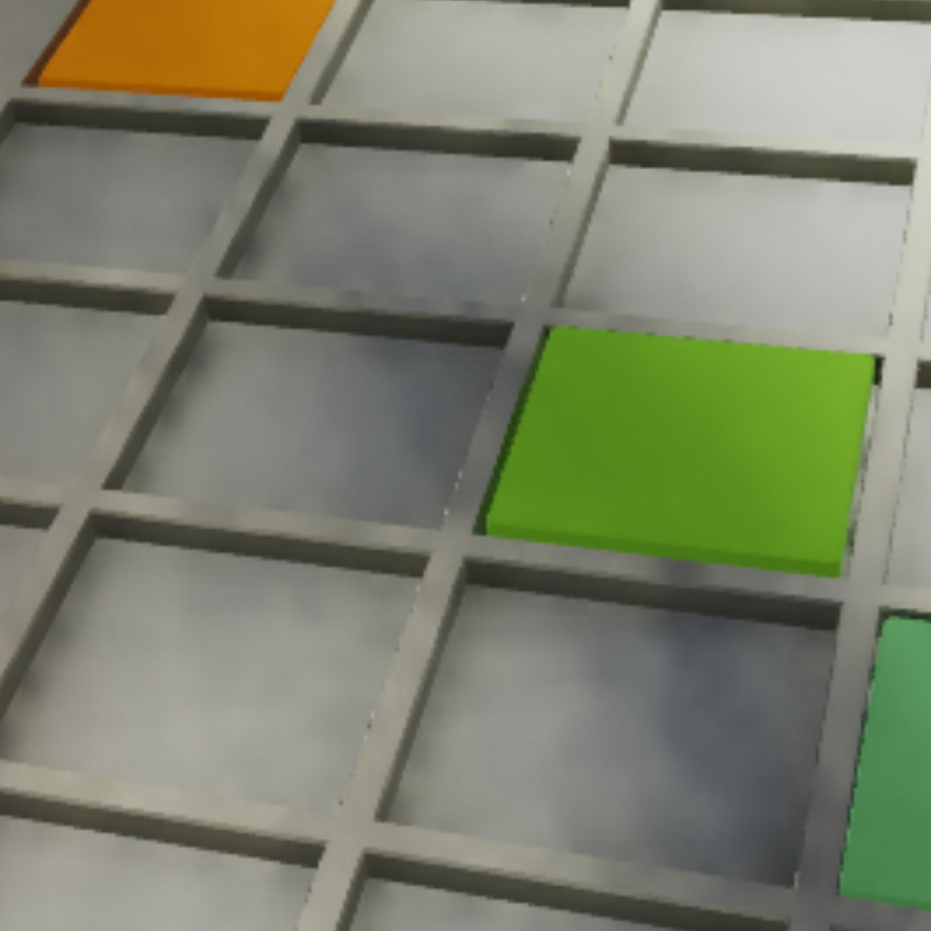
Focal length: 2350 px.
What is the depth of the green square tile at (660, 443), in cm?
17.9
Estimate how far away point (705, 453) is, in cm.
18.0
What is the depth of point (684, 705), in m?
0.165
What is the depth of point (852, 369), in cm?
18.6
